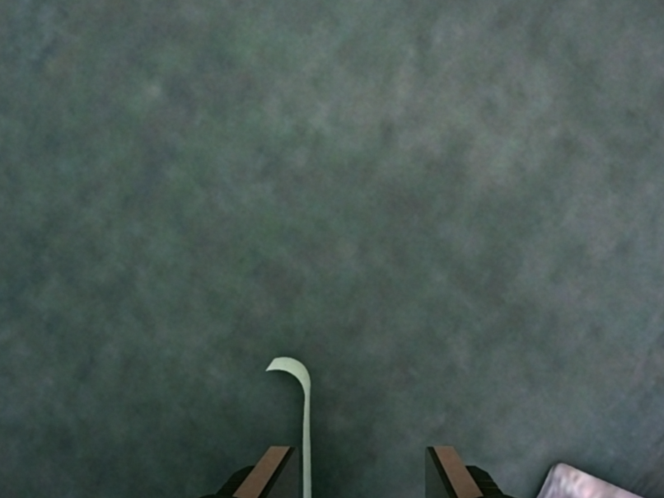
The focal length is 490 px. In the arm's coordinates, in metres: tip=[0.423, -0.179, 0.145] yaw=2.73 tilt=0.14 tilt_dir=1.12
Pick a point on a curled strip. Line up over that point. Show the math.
Curled strip: pixel (278, 362)
Where the gripper would land: (366, 397)
Gap right in the picture ~ -0.033 m
Gap up in the picture ~ 0.015 m
Picture right, in the arm's axes = (cos(yaw), sin(yaw)) = (cos(2.73), sin(2.73)) = (-0.916, 0.400)
Picture up, in the arm's axes = (-sin(yaw), cos(yaw)) = (-0.400, -0.916)
Move = gap right * picture right + gap up * picture up = -0.033 * (-0.916, 0.400) + 0.015 * (-0.400, -0.916) = (0.024, -0.027) m
Goal = tip + move = (0.423, -0.179) + (0.024, -0.027) = (0.447, -0.206) m
Distance to move = sqrt(0.024**2 + (-0.027)**2) = 0.036 m
Lined up to begin with (within 0.02 m)? 0.036 >= 0.02, so no
